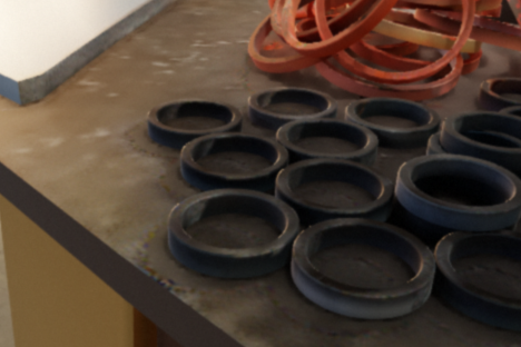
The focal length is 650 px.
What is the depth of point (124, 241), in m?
0.127
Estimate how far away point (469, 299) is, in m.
0.108
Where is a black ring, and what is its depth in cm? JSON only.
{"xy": [239, 181], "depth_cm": 14.2}
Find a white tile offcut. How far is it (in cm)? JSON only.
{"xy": [77, 17], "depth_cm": 25.1}
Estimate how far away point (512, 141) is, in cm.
16.2
